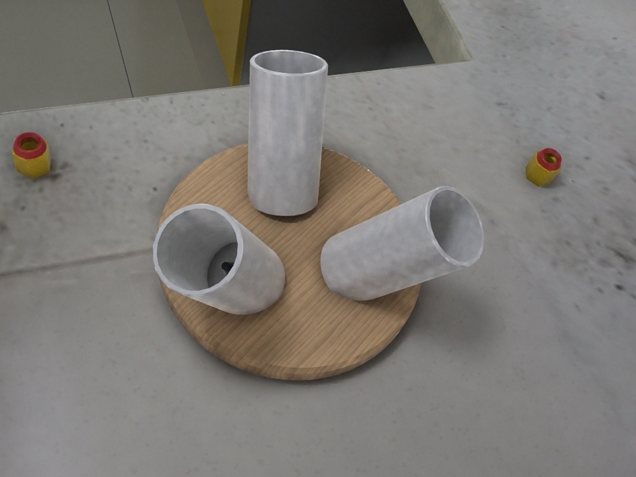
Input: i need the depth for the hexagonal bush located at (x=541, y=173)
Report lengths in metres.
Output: 0.605 m
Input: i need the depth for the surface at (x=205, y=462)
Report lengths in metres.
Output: 0.452 m
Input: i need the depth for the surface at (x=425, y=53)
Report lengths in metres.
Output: 1.775 m
